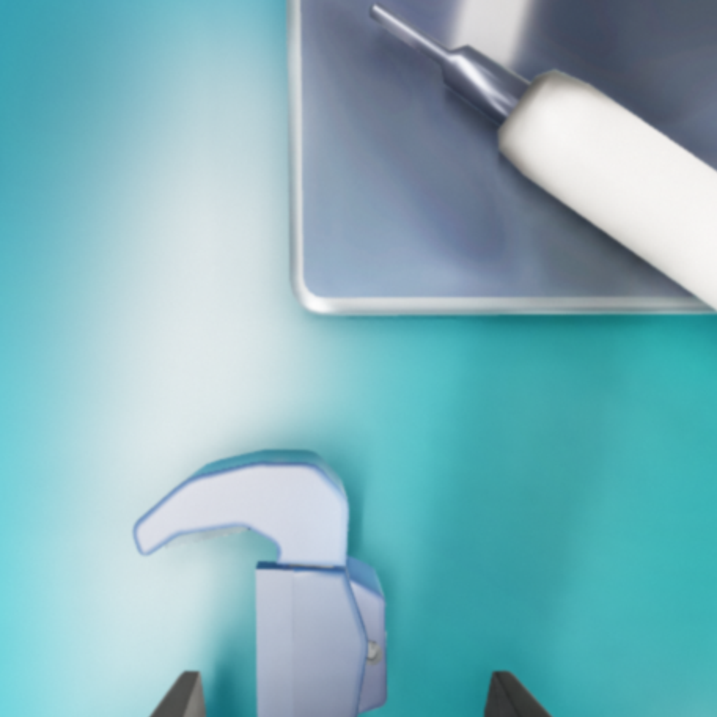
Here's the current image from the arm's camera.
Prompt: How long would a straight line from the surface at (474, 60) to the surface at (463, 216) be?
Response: 0.024 m.

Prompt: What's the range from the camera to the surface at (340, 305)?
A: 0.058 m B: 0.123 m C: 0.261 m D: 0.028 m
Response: B

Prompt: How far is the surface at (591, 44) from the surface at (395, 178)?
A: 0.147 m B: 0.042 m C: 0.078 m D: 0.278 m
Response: B

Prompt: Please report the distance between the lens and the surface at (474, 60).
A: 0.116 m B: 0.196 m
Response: A

